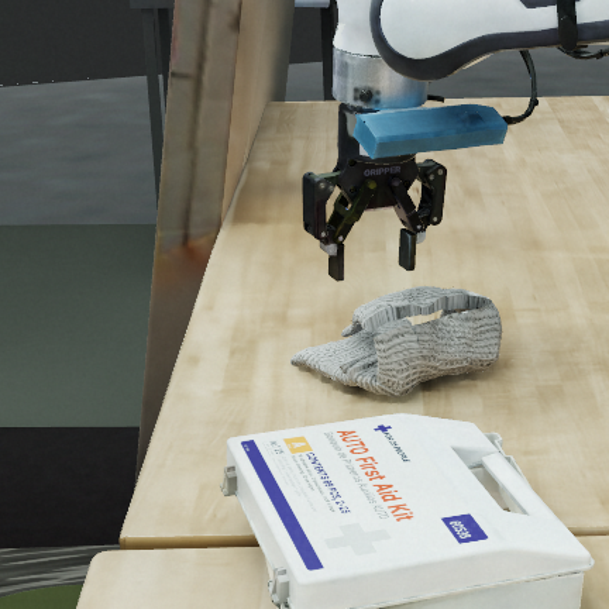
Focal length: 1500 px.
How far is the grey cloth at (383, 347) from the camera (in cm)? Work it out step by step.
Real size ≈ 18.1 cm
Edge pixels: (314, 369), (499, 312)
Size in pixels = sqrt((499 - 314)^2 + (369 - 312)^2) = 194 px
Distance = focal length * real size / size in pixels = 1500 * 18.1 / 194 = 139.9 cm
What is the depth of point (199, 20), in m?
1.793
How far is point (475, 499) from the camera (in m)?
1.033
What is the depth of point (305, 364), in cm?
141.7
